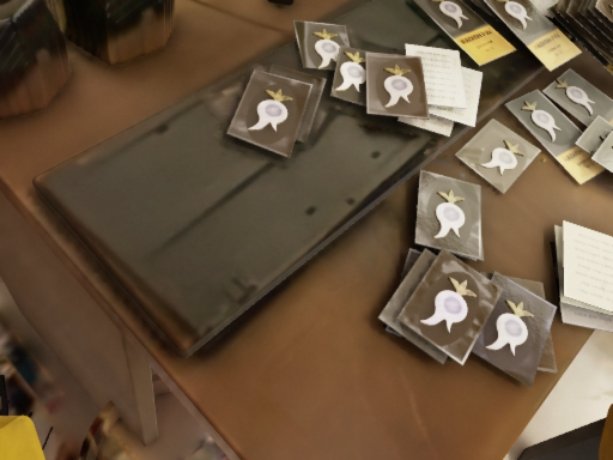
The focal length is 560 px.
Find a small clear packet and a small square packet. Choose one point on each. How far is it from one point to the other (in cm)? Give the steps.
Small clear packet: at (461, 206), depth ~ 35.6 cm
Small square packet: at (393, 89), depth ~ 36.7 cm
Difference across the image ~ 8.7 cm
Depth difference = 36.7 - 35.6 = 1.1 cm
Straight-line distance = sqrt(difference across the image**2 + depth difference**2) = sqrt(8.7**2 + 1.1**2) = 8.8 cm
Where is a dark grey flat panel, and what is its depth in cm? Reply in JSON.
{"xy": [170, 227], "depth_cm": 30.0}
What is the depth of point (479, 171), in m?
0.39
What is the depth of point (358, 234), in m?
0.34
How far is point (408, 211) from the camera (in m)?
0.36
